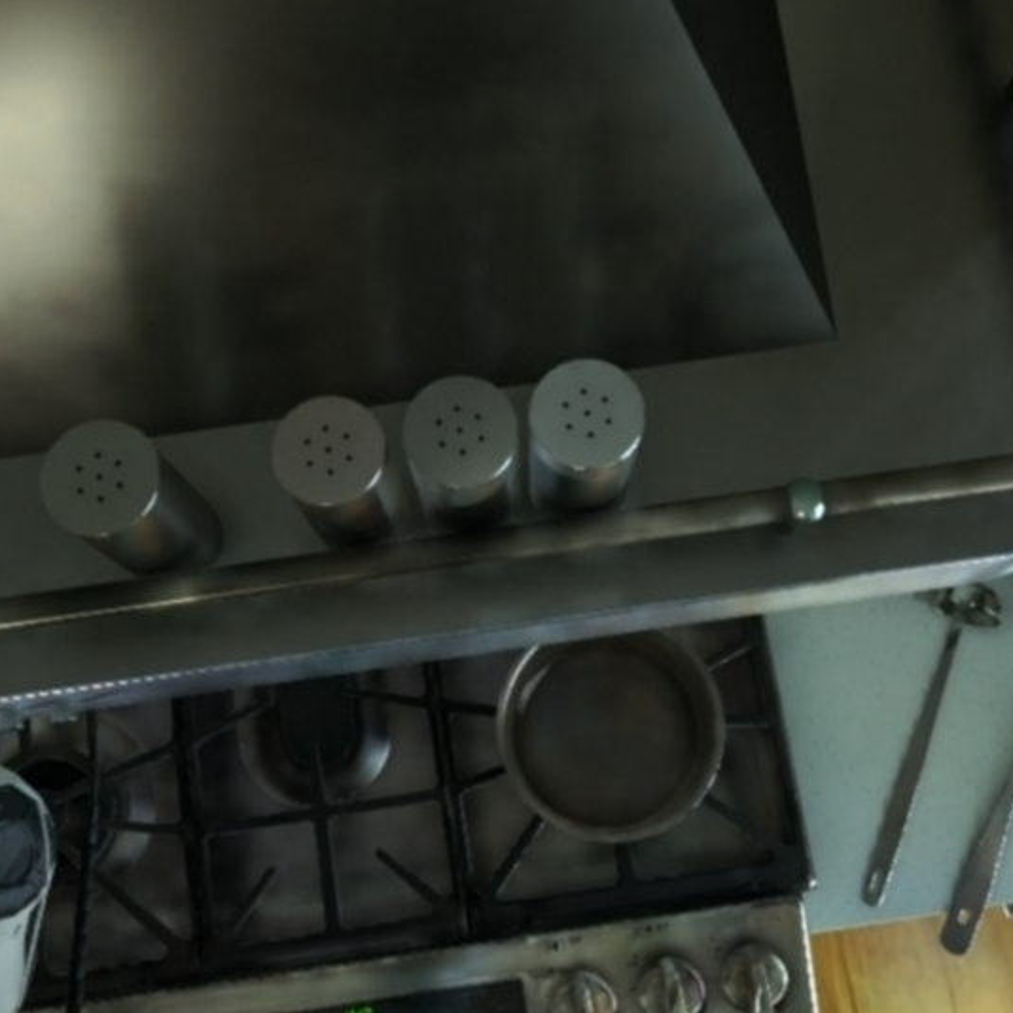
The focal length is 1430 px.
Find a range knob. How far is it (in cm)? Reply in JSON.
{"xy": [748, 981], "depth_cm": 114.2}
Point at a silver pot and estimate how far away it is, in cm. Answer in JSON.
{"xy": [639, 693], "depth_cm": 118.8}
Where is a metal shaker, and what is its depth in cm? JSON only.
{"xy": [580, 421], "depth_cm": 37.5}
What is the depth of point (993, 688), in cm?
123.2
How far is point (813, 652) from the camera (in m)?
1.24
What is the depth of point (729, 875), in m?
1.15
